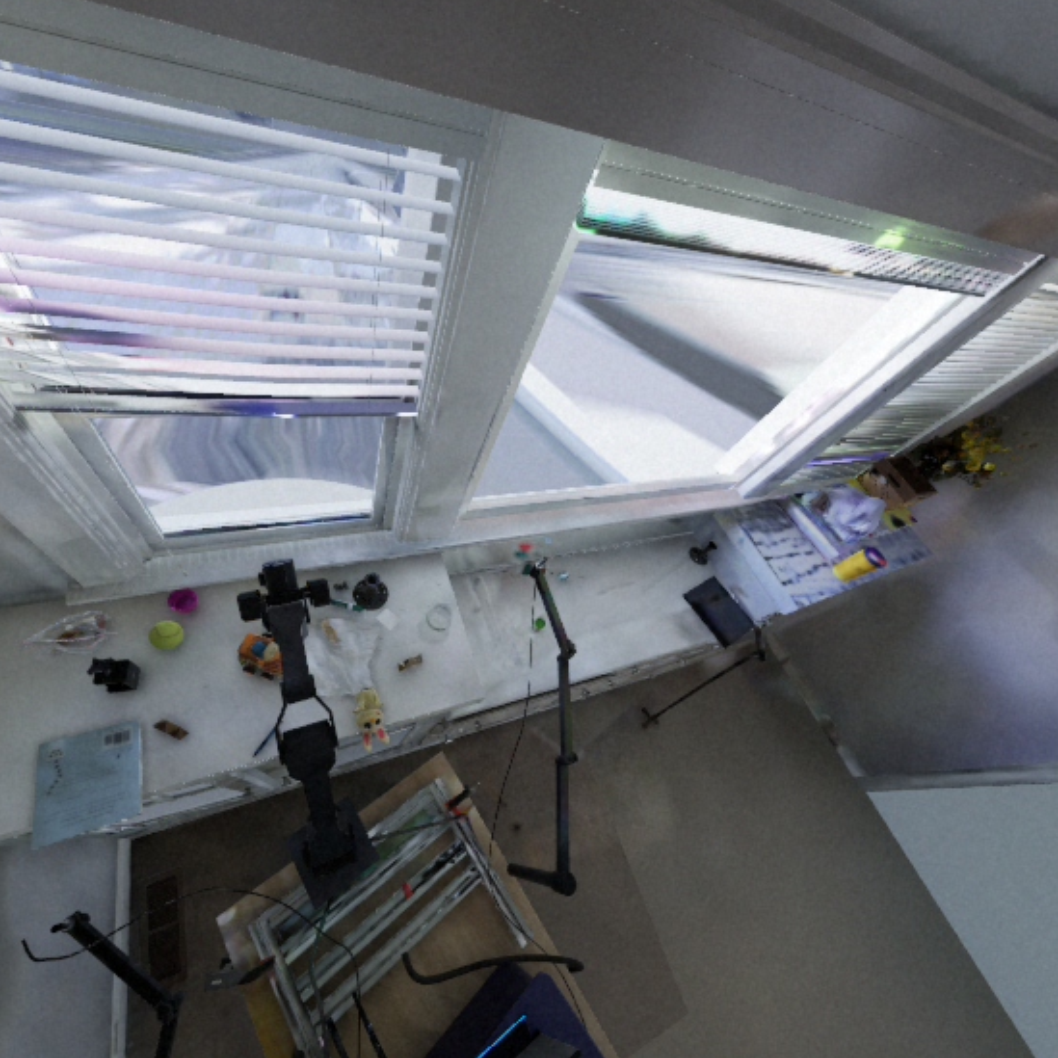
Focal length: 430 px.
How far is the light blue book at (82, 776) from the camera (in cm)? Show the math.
True size: about 18.3 cm
Endpoints: (72, 736), (97, 828)
Size in the image = sqrt((97 - 72)^2 + (828 - 736)^2) = 95 px
Depth = focal length * true size / size in the image = 430 * 18.3 / 95 = 82.8 cm
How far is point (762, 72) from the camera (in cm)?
49.9
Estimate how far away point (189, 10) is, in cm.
35.0
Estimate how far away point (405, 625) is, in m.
1.163
